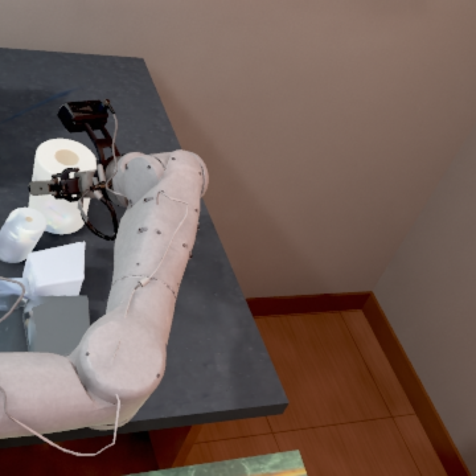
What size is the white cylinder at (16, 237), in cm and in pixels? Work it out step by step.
True size ~ 10.0 cm
Opposite edges: (3, 261), (35, 208)
Size in the image = sqrt((35 - 3)**2 + (261 - 208)**2) = 62 px
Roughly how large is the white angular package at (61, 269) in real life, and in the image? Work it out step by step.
True size ~ 9.7 cm
Opposite edges: (23, 269), (84, 269)
Size in the image = 84 - 23 = 61 px
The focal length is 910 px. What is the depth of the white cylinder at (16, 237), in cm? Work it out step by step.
Distance = focal length * true size / size in the image = 910 * 10.0 / 62 = 146.8 cm
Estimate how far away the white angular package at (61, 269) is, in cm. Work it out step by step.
Distance = focal length * true size / size in the image = 910 * 9.7 / 61 = 144.7 cm
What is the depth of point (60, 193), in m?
1.363
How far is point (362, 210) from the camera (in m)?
2.739
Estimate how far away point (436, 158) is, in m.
2.670
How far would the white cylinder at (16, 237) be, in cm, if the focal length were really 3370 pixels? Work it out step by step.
Distance = focal length * true size / size in the image = 3370 * 10.0 / 62 = 543.5 cm
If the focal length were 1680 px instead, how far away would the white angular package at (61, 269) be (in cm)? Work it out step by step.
Distance = focal length * true size / size in the image = 1680 * 9.7 / 61 = 267.1 cm
